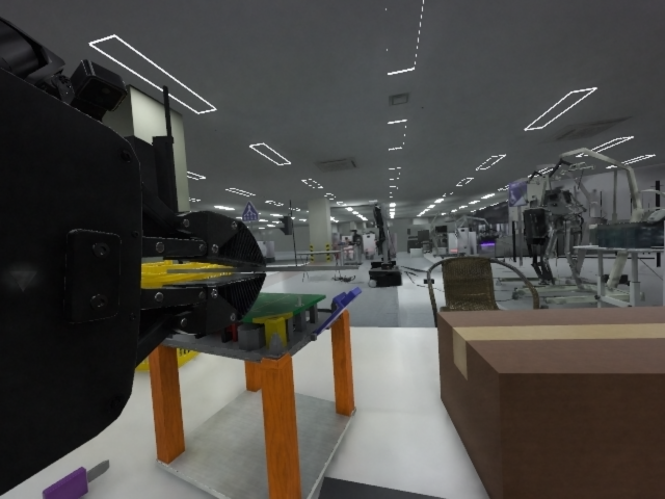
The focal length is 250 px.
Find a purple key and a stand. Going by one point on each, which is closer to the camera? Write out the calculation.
Purple key: at (80, 480), depth ≈ 23.5 cm
Stand: at (307, 434), depth ≈ 28.7 cm
Comparison: 23.5 < 28.7
Closer to the camera: purple key
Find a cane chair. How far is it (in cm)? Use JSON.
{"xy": [476, 271], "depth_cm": 173.3}
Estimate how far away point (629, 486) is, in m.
0.179
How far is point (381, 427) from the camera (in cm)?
29.9
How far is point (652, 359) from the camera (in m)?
0.192
